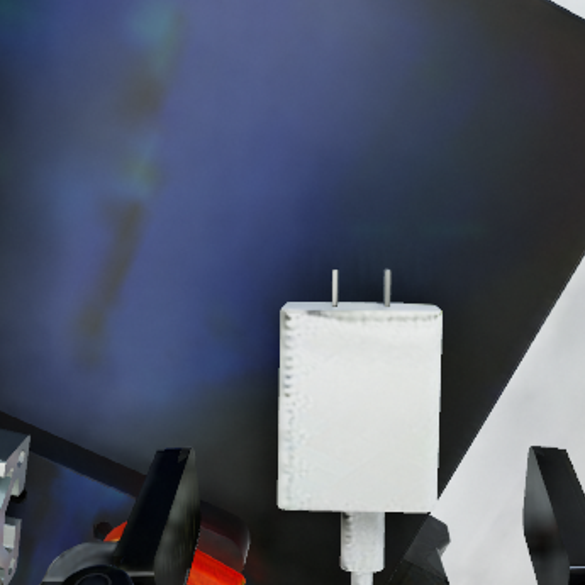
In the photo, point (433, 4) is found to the right of the gripper.
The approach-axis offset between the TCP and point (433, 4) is 53 mm.
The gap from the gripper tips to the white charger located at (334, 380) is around 21 mm.
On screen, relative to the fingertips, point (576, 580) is lower.
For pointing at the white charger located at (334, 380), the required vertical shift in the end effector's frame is up.
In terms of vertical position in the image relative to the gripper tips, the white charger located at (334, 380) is further up.
